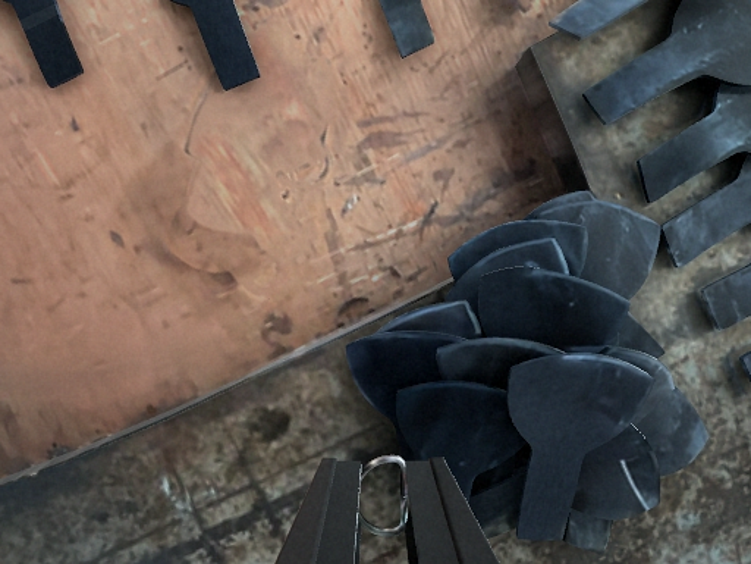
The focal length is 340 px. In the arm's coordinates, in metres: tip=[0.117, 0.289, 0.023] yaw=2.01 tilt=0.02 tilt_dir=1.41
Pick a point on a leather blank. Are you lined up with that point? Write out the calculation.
Leather blank: at (213, 19)
Where the gripper would land: (378, 421)
Offset right in the picture ≈ -0.074 m
Offset up in the picture ≈ 0.185 m
Picture right, in the arm's axes = (cos(yaw), sin(yaw)) = (cos(2.01), sin(2.01)) = (-0.425, 0.905)
Picture up, in the arm's axes = (-sin(yaw), cos(yaw)) = (-0.905, -0.425)
Move = offset right · picture right + offset up · picture up = -0.074 · (-0.425, 0.905) + 0.185 · (-0.905, -0.425) = (-0.136, -0.146) m
Goal = tip + move = (0.117, 0.289) + (-0.136, -0.146) = (-0.019, 0.143) m
Length of the move = √((-0.136)² + (-0.146)²) = 0.200 m
Lined up (within 0.02 m)? 0.200 ≥ 0.02, so no
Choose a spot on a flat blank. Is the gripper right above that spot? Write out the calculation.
Flat blank: at (671, 163)
Where the gripper would land: (378, 421)
Offset right in the picture ≈ 0.130 m
Offset up in the picture ≈ 0.116 m
Picture right, in the arm's axes = (cos(yaw), sin(yaw)) = (cos(2.01), sin(2.01)) = (-0.425, 0.905)
Picture up, in the arm's axes = (-sin(yaw), cos(yaw)) = (-0.905, -0.425)
Move = offset right · picture right + offset up · picture up = 0.130 · (-0.425, 0.905) + 0.116 · (-0.905, -0.425) = (-0.160, 0.068) m
Goal = tip + move = (0.117, 0.289) + (-0.160, 0.068) = (-0.043, 0.357) m
Length of the move = √((-0.160)² + 0.068²) = 0.174 m
Lined up (within 0.02 m)? 0.174 ≥ 0.02, so no
